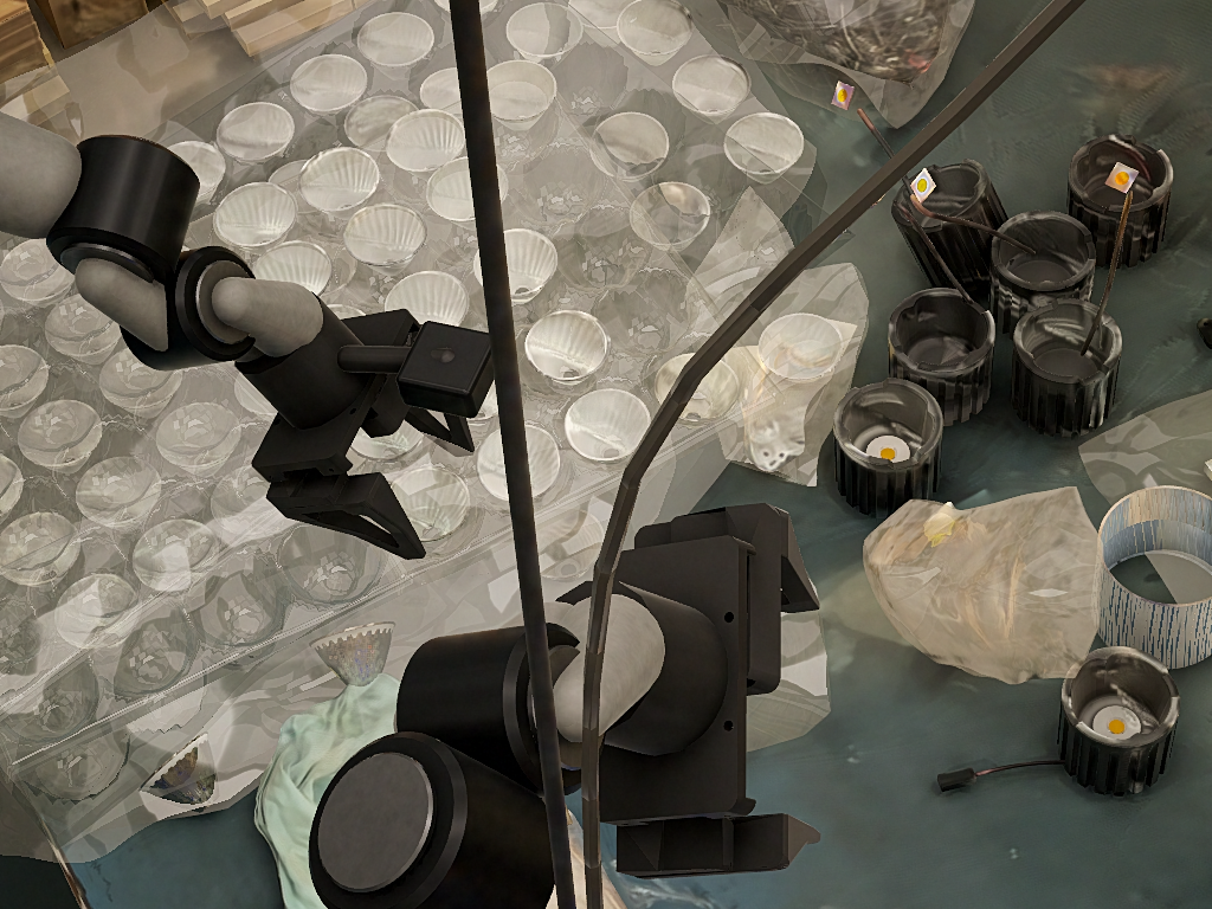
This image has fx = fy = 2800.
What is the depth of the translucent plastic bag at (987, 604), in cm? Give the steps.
Actual size ≈ 9.2 cm
Endpoints: (979, 506), (993, 678)
Size in pixels = √((993 − 979)² + (678 − 506)²) = 173 px
Distance = focal length × actual size / size in pixels = 2800 × 9.2 / 173 = 148.9 cm
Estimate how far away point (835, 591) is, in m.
1.57
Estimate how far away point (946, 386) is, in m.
1.60
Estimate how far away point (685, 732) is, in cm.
100.6
